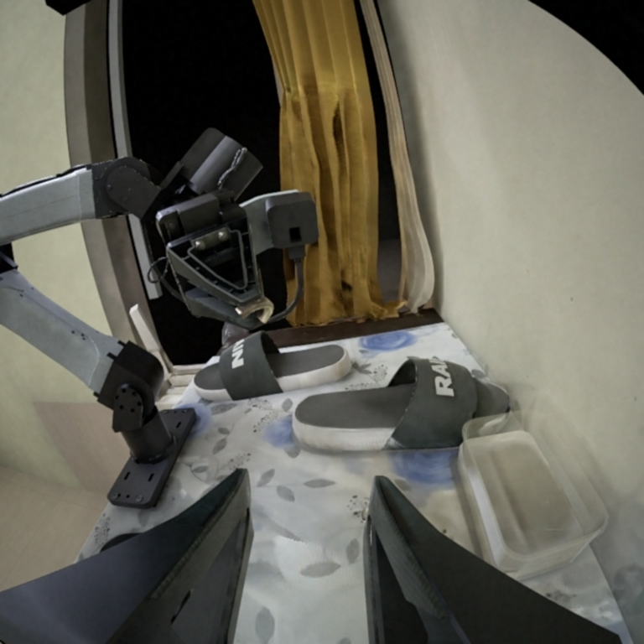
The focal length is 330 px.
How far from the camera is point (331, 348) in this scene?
58.4cm

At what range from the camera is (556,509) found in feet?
0.681

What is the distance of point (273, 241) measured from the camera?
27.7 cm

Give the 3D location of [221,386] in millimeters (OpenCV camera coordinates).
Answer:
(-166, 108, 524)

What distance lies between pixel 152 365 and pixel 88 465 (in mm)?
1260

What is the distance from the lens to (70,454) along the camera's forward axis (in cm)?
110.3

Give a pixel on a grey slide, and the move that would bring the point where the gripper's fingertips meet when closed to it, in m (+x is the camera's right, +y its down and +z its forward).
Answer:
(424, 394), offset (0.117, 0.029, 0.254)

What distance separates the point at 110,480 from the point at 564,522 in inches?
61.96

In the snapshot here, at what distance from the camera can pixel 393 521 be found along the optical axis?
62 millimetres

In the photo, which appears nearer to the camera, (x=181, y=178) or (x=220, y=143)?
(x=220, y=143)

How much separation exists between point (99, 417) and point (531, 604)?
51.76 inches

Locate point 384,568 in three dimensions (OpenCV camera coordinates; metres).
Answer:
(0.017, 0.066, 0.070)

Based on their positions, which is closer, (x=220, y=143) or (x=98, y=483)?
(x=220, y=143)

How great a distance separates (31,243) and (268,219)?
1.035 meters

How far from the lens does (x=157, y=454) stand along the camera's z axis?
14.45 inches

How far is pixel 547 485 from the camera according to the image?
9.27 inches

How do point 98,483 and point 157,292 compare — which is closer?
point 157,292

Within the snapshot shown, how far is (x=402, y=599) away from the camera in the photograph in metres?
0.063

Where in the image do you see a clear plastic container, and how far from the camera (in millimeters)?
[521,492], 238 millimeters
